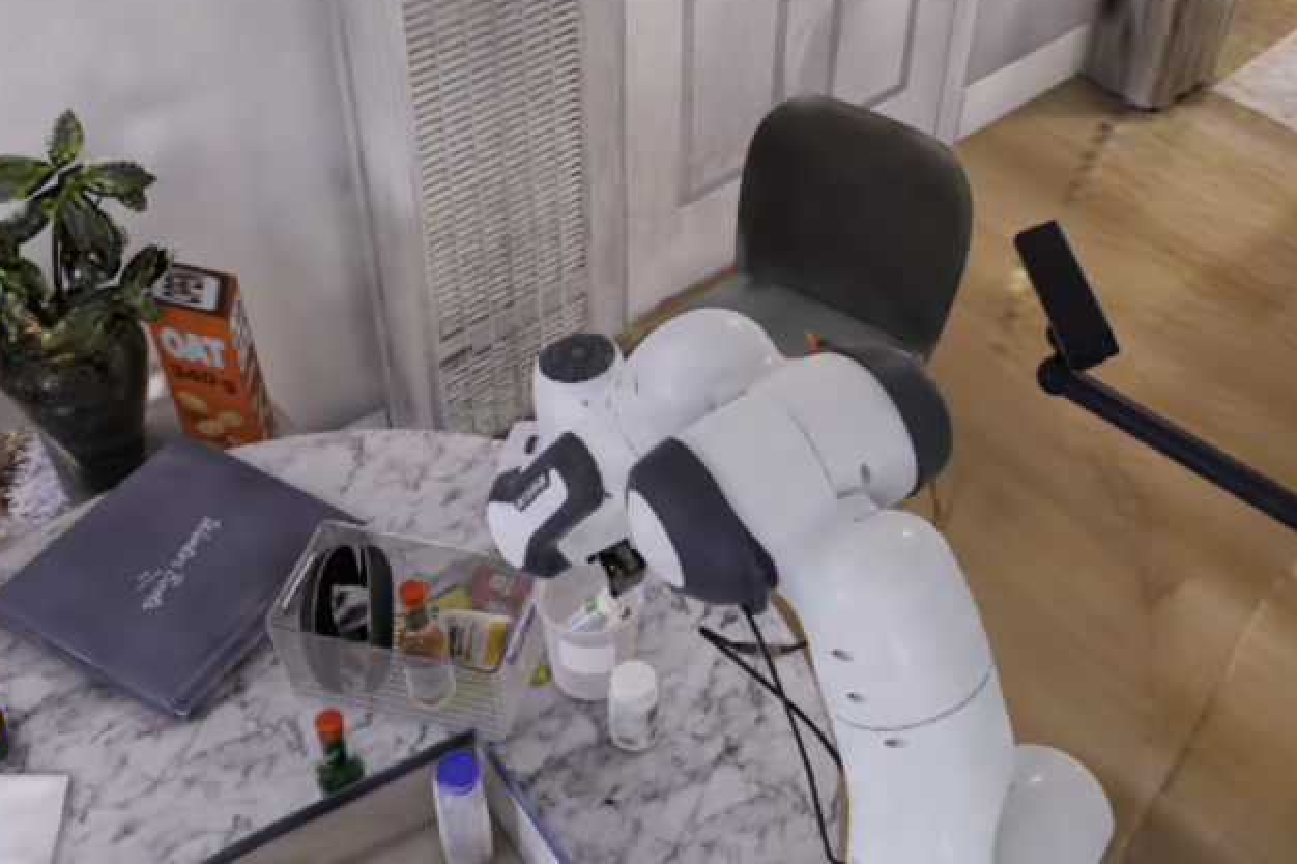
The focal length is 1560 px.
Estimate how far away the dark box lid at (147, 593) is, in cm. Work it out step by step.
True span: about 31.6 cm
Endpoints: (78, 669), (261, 470)
Apparent span = sqrt((261 - 78)^2 + (669 - 470)^2) = 270 px
Depth = focal length * true span / apparent span = 1560 * 31.6 / 270 = 182.6 cm
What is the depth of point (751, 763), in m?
1.658
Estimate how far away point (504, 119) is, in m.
2.499
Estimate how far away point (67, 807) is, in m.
1.573
